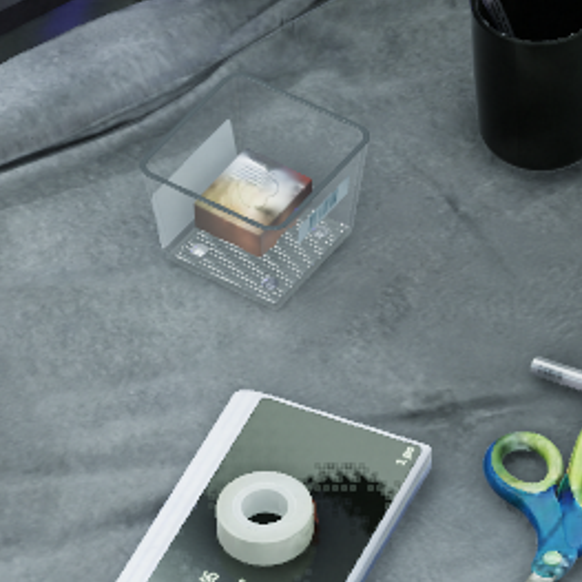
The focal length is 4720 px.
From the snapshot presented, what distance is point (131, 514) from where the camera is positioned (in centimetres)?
261.9

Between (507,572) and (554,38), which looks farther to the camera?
(554,38)

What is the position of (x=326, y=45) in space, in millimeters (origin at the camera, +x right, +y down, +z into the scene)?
(22, -150, 2881)

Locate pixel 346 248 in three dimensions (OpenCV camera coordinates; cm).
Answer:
(3.2, -2.5, 275.9)

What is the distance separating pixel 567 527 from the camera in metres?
2.585

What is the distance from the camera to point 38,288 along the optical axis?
107.99 inches

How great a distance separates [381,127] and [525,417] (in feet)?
0.826

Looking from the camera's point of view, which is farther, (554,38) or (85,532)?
(554,38)

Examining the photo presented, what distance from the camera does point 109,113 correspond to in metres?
2.844

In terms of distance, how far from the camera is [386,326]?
2714mm

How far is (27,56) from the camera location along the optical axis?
2.859 m

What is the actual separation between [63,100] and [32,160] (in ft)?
0.142

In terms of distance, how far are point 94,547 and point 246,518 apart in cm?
9.5

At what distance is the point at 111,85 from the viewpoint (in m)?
2.846

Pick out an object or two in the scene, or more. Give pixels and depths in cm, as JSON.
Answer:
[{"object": "tape roll", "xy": [275, 499], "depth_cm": 258.4}, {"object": "black mug", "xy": [567, 69], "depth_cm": 273.6}, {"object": "clear box", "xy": [204, 153], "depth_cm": 275.2}]

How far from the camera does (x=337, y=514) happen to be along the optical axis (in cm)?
259.1

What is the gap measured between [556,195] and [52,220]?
0.298 m
